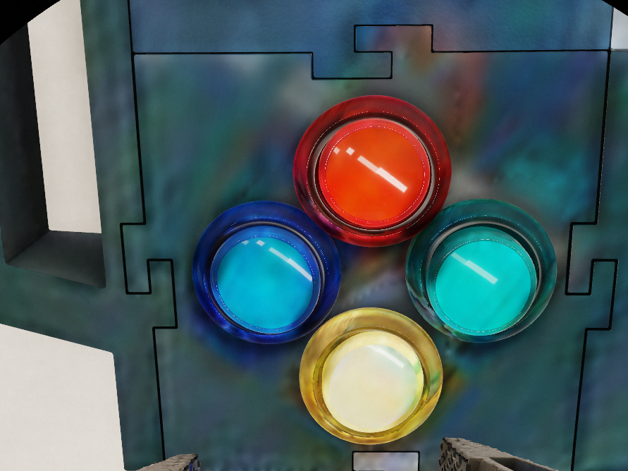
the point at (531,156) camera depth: 177 millimetres
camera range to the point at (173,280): 186 millimetres
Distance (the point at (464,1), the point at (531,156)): 36 millimetres
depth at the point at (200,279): 181 millimetres
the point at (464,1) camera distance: 169 millimetres
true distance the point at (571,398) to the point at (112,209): 115 millimetres
